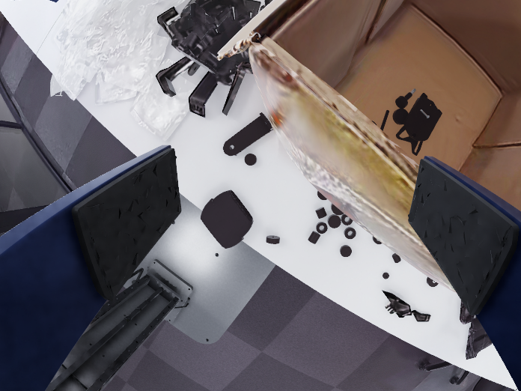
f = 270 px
Looking at this frame, how far are the fingertips from the point at (298, 52), in inches? Round it. Just the number. 5
left or right for the point at (203, 40) left
Along the approach axis only, how far from the fingertips to the point at (203, 40), in inches? Round it. Just the number. 14
Should the arm shift up or down, in the image from its camera, to be aimed at the point at (203, 40)? up
